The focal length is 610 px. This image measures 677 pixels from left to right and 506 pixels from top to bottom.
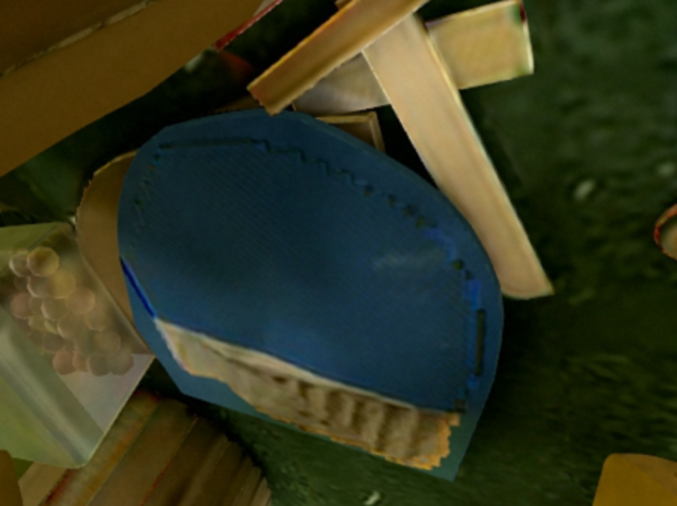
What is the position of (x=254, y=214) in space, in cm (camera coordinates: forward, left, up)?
(10.3, 1.4, 0.7)

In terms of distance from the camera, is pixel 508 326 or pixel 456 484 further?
pixel 456 484

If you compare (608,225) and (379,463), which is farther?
(379,463)

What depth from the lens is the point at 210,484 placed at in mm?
152

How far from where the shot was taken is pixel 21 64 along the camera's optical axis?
0.114 m

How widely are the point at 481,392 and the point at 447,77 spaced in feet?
0.192

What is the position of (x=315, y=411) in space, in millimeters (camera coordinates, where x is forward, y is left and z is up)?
(135, 5, -35)

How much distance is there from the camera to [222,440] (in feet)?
0.526

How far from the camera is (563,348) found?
4.26 inches

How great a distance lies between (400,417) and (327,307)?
0.031 metres

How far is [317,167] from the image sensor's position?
9.3 centimetres

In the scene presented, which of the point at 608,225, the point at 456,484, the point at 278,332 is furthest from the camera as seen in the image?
the point at 456,484

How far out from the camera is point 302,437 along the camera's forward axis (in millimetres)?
155

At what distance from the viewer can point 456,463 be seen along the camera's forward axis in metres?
0.129

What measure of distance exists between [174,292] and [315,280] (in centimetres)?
3.4

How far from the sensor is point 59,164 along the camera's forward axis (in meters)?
0.122

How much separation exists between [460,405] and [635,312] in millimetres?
35
